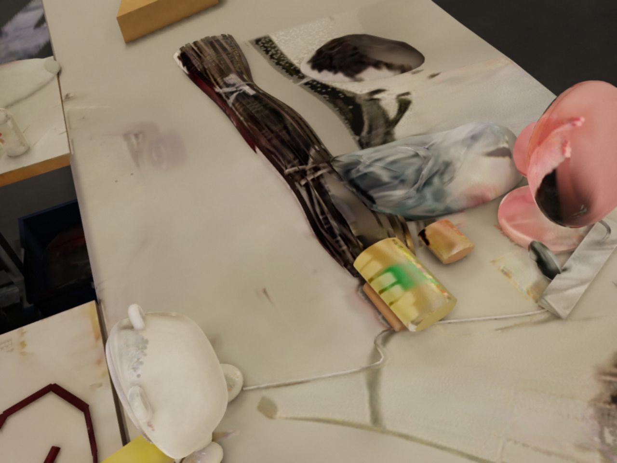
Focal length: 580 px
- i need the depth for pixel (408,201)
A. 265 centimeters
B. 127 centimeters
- B
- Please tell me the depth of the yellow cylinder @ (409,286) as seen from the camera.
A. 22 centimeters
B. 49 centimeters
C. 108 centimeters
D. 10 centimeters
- C
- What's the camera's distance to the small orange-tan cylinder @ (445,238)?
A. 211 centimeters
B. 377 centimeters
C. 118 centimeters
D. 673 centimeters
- C
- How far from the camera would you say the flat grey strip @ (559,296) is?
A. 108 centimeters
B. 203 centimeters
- A
